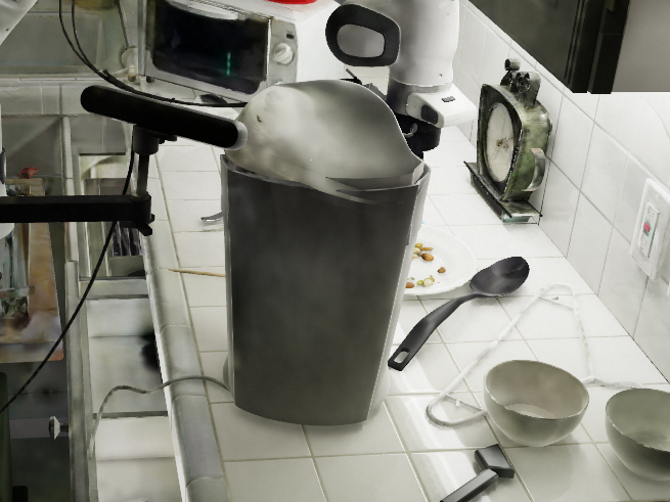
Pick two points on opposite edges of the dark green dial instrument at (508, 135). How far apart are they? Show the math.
Actual span ~ 25.8 cm
Opposite edges: (499, 219), (517, 58)
Span in pixels = sqrt((517 - 499)**2 + (219 - 58)**2) = 162 px
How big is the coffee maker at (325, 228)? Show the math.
Actual span ~ 39.8 cm
Opposite edges: (325, 80), (325, 426)
Span in pixels = 426 - 80 = 346 px
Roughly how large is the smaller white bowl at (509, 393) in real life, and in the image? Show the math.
Actual span ~ 11.9 cm
Opposite edges: (485, 403), (589, 403)
Span in pixels = 589 - 485 = 104 px
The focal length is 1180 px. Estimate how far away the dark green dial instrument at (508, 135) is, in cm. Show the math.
Depth = focal length * actual span / span in pixels = 1180 * 25.8 / 162 = 187.9 cm
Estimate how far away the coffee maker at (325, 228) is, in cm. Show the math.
Depth = focal length * actual span / span in pixels = 1180 * 39.8 / 346 = 135.7 cm
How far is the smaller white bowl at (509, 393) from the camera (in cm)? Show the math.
Depth = focal length * actual span / span in pixels = 1180 * 11.9 / 104 = 135.0 cm
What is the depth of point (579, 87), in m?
1.045
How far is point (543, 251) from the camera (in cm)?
180.6
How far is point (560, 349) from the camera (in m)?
1.559
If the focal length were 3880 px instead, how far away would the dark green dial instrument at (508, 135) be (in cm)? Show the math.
Depth = focal length * actual span / span in pixels = 3880 * 25.8 / 162 = 617.9 cm
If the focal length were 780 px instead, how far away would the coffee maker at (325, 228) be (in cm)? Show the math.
Depth = focal length * actual span / span in pixels = 780 * 39.8 / 346 = 89.7 cm
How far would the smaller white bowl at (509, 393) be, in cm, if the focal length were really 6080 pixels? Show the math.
Depth = focal length * actual span / span in pixels = 6080 * 11.9 / 104 = 695.7 cm
